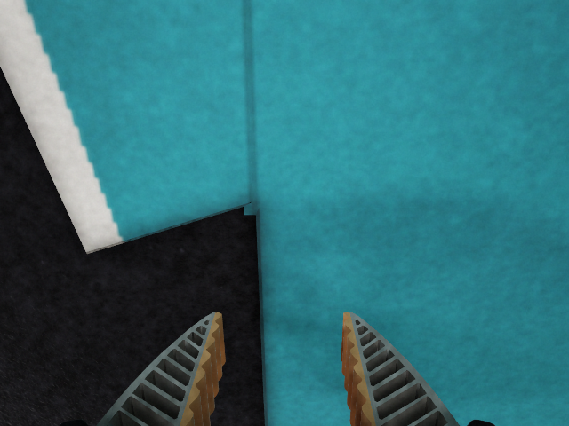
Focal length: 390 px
Point <553, 87>: how do the jaws need to move on all three axes to get there? In inches, please. Just the number. Use signs: + is left and down and forward. -2.5, -2.5, +0.6
How far from the camera would you say point <508, 351> is? In inches, please. Just the number. 4.8
Is point <508, 351> within 1 inch of the gripper's line of approach? Write 1 for yes and 0 for no. 0
How distant is point <44, 390> from the gripper fingertips? In inches, please. Just the number. 3.7
